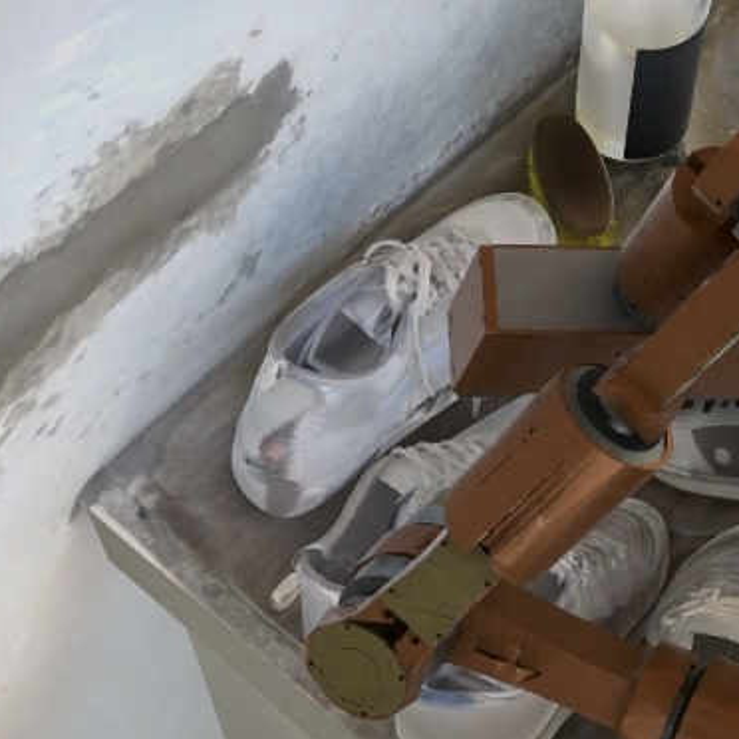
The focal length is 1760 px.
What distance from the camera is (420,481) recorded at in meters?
1.291

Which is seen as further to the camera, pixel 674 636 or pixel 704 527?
pixel 704 527

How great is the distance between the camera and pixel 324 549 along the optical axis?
127.0 centimetres

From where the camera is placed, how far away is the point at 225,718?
5.961 feet

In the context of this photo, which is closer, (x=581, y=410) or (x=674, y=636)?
(x=581, y=410)

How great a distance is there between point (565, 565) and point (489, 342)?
411 mm

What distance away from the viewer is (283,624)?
4.447 feet

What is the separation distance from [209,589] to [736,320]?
664 mm

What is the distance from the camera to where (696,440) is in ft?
4.323

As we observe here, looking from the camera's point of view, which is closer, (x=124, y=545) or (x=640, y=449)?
(x=640, y=449)

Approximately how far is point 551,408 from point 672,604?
1.720 feet

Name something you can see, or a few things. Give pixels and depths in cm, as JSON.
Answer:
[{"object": "white grey sneaker", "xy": [344, 390], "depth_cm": 122.6}]

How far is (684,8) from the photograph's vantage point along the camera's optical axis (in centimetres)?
130.2

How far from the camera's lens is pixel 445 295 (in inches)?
51.00

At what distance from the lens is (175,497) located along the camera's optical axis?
4.326 feet

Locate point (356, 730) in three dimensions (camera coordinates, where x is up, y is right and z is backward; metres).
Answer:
(-0.250, -0.009, -1.220)

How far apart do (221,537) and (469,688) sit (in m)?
0.222

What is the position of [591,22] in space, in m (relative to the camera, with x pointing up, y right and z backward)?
(0.262, 0.167, -1.344)
